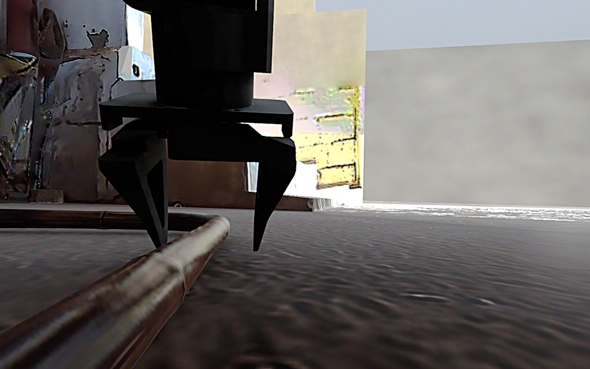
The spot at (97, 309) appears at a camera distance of 7 cm.
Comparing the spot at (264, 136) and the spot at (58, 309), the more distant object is the spot at (264, 136).
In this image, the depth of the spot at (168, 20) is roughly 16 cm.
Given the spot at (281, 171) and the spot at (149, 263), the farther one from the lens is the spot at (281, 171).
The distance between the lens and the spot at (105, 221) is 39 cm.
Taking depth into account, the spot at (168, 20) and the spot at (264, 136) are 7 cm apart.
